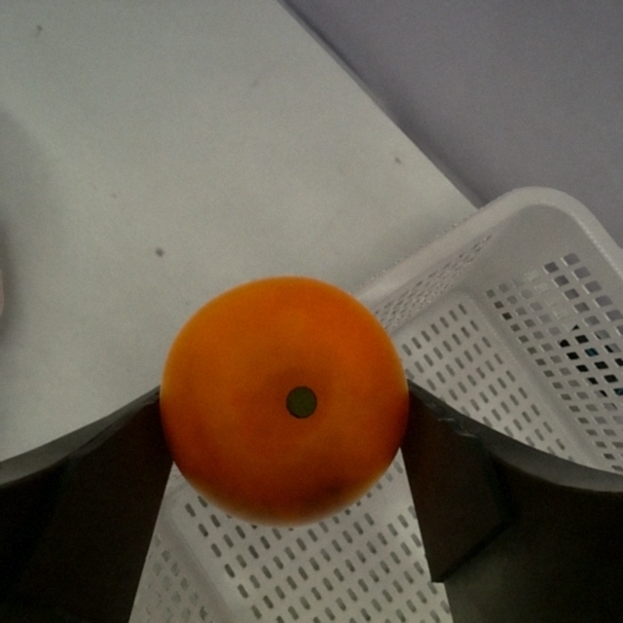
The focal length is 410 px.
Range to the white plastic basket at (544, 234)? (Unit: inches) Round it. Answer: Roughly 10 inches.
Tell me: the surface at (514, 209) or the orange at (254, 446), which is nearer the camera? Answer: The orange at (254, 446).
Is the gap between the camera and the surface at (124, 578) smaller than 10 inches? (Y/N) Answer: Y.
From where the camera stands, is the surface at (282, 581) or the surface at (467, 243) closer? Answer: The surface at (467, 243).
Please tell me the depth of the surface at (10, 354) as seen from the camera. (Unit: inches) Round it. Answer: Roughly 11 inches.
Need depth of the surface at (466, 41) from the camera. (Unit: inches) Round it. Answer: Roughly 11 inches.
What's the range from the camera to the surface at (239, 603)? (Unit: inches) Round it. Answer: Roughly 11 inches.
